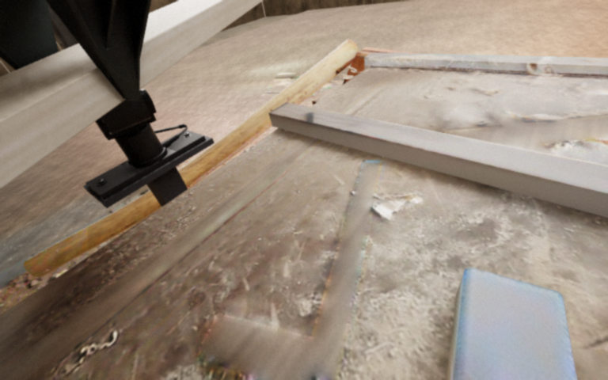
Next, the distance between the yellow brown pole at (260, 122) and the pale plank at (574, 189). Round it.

125 centimeters.

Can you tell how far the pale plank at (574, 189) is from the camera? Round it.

28 centimeters.

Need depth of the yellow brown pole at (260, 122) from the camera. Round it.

137 centimeters.

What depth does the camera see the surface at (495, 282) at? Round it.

20 centimeters.

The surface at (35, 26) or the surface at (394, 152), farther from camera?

The surface at (394, 152).

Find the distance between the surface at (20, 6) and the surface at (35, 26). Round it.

1 centimeter.

